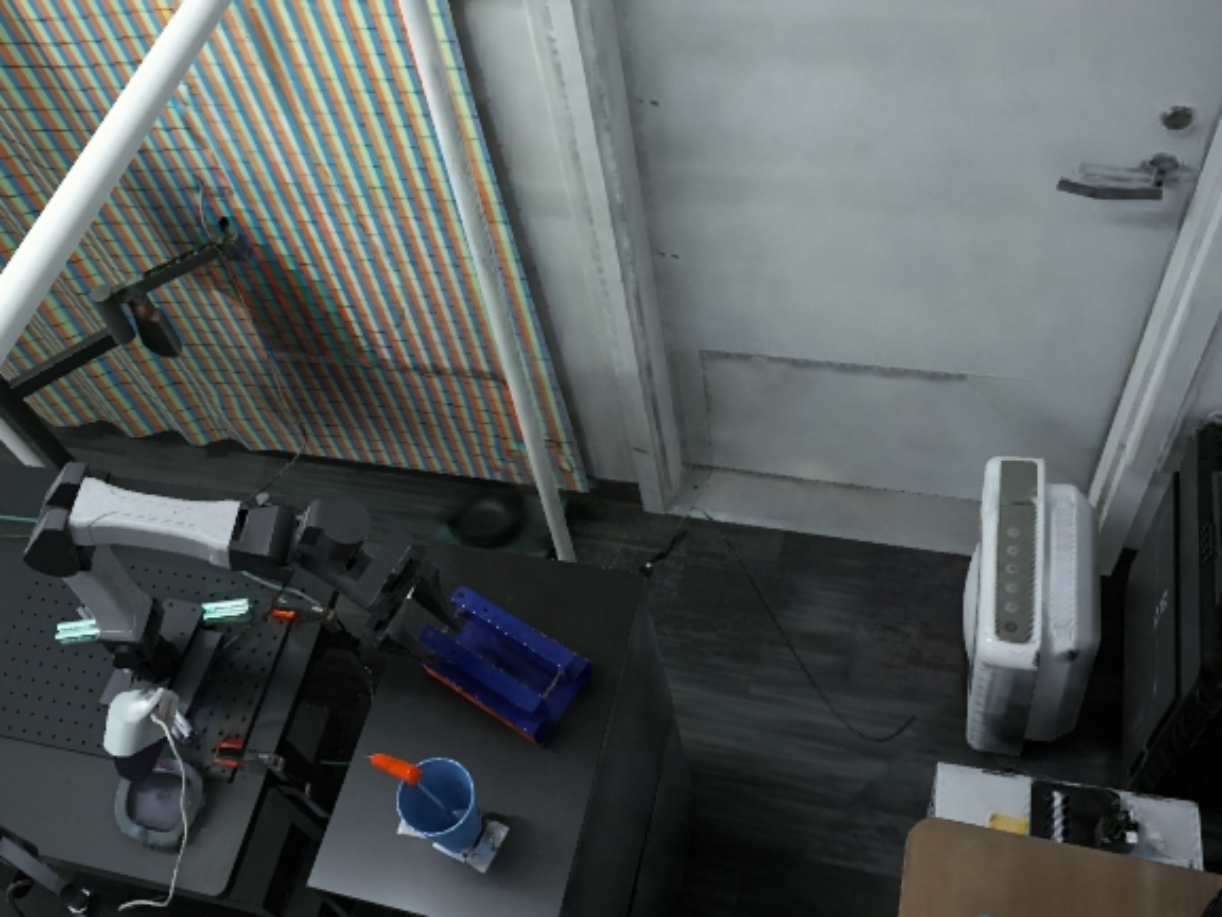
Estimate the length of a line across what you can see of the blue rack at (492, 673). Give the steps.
True size ≈ 12.0 cm
Edge pixels: (474, 702), (525, 624)
Size in pixels = √((525 - 474)² + (702 - 624)²) = 93 px
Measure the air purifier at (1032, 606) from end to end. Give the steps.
True size ≈ 54.8 cm
Edge pixels: (1032, 458), (1032, 740)
Size in pixels = 740 - 458 = 282 px
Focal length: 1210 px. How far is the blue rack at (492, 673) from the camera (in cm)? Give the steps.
Depth = focal length × true size / size in pixels = 1210 × 12.0 / 93 = 156.1 cm
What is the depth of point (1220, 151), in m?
1.705
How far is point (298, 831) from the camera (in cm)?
238.0
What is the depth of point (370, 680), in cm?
194.0
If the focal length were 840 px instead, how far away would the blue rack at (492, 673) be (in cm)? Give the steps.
Depth = focal length × true size / size in pixels = 840 × 12.0 / 93 = 108.4 cm
